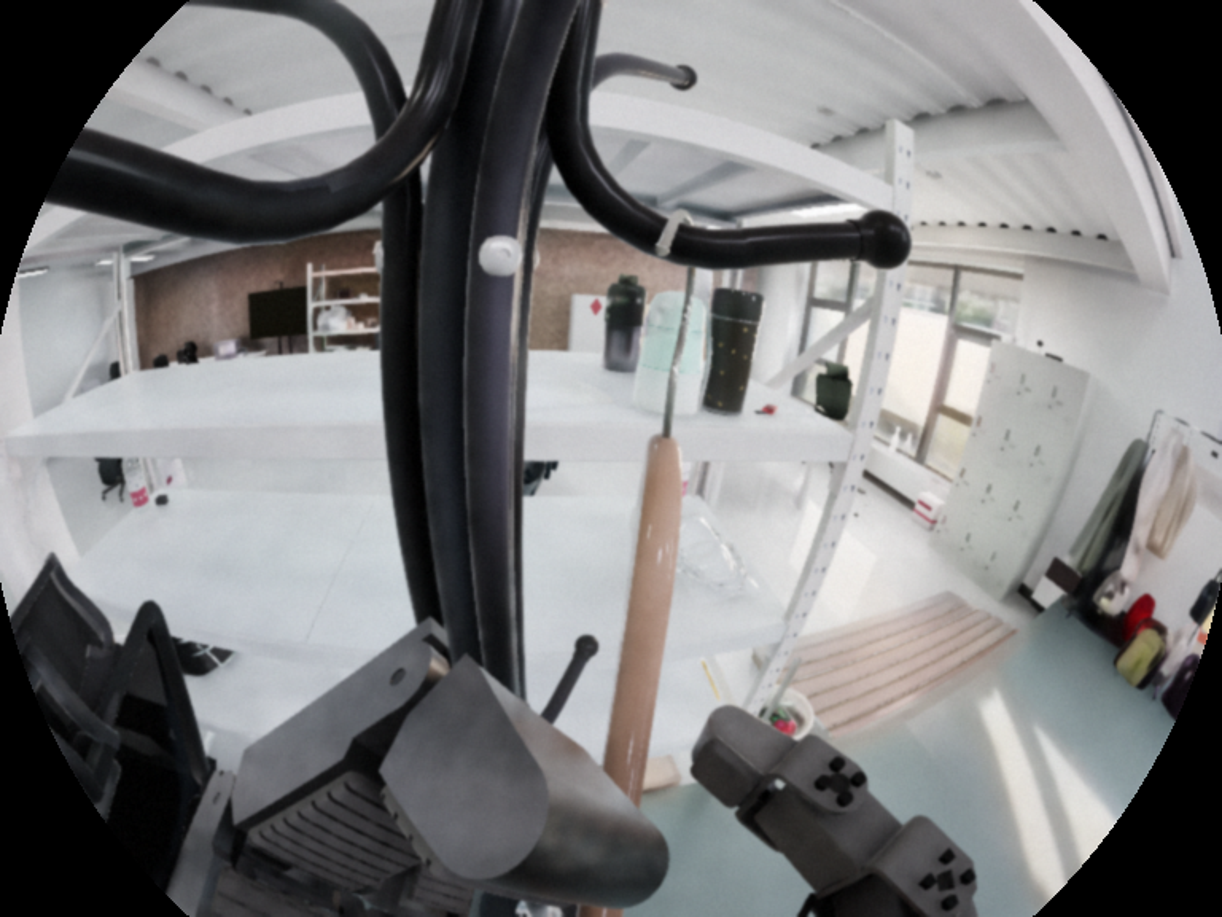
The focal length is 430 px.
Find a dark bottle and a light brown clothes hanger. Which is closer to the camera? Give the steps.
Dark bottle: pixel (621, 344), depth ≈ 85.7 cm
Light brown clothes hanger: pixel (640, 707), depth ≈ 10.3 cm
Comparison: 10.3 < 85.7
Closer: light brown clothes hanger
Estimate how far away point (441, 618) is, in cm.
16.8
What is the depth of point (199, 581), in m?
0.647
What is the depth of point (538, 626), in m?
0.769
